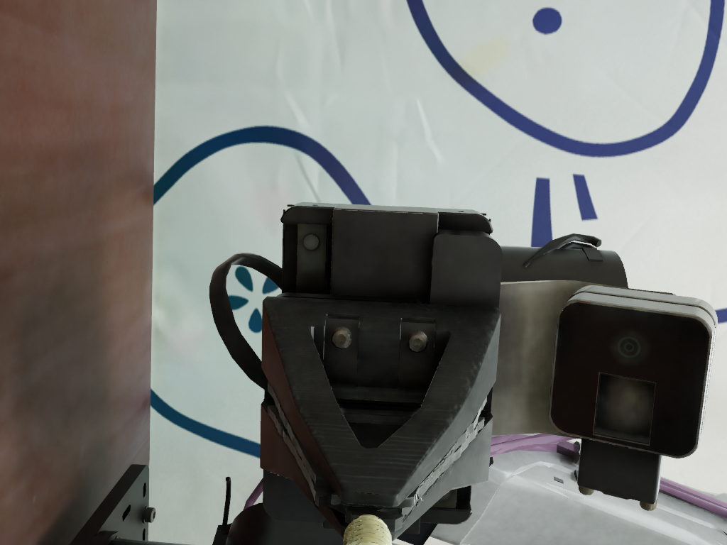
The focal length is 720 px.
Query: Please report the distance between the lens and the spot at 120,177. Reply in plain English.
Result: Looks like 49.3 centimetres.
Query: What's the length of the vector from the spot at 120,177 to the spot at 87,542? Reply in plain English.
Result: approx 23.5 centimetres
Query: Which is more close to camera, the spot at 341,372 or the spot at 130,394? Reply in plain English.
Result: The spot at 341,372 sits closer.
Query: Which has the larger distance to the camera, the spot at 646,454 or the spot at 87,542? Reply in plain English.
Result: It's the spot at 87,542.
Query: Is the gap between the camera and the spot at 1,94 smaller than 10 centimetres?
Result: no
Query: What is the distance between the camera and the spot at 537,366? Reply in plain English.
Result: That's 23.7 centimetres.
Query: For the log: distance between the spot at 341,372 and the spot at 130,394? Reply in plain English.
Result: Estimated: 39.6 centimetres.
